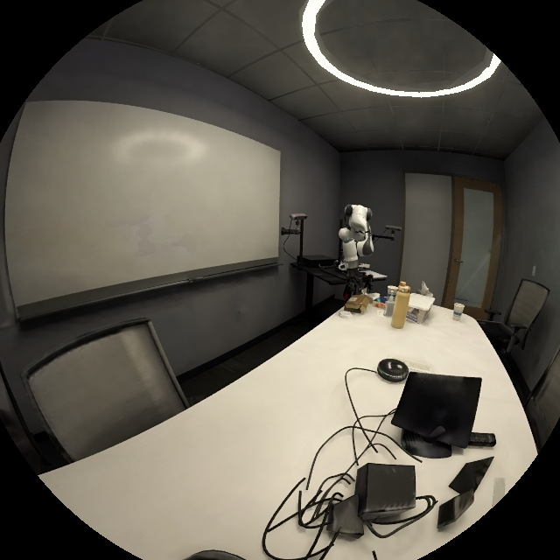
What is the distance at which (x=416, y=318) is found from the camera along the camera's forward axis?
1207mm

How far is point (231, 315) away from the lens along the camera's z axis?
1.979m

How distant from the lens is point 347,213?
153.4cm

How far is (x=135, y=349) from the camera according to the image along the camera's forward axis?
1.832 ft

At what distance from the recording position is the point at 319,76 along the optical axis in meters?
1.313

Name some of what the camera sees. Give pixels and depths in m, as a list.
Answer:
- black tablet (450, 403): 0.389 m
- white box lid (424, 305): 1.197 m
- brown cardboard box (361, 304): 1.400 m
- chair (517, 327): 0.892 m

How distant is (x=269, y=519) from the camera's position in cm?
24.3

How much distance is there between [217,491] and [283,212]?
2406 millimetres

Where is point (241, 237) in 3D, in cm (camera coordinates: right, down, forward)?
(-35.1, -38.3, 189.0)

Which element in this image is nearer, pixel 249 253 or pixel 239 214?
pixel 239 214

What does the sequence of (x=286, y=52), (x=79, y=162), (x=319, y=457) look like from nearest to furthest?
(x=319, y=457), (x=79, y=162), (x=286, y=52)

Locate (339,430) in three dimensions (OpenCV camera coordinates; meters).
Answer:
(0.169, 0.423, 0.487)

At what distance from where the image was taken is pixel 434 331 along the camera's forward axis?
3.514 ft

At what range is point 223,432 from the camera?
0.489 meters

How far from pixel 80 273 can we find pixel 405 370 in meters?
1.730

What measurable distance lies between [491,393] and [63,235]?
2.211 m

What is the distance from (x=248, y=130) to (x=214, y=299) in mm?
1629

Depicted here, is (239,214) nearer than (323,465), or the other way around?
(323,465)
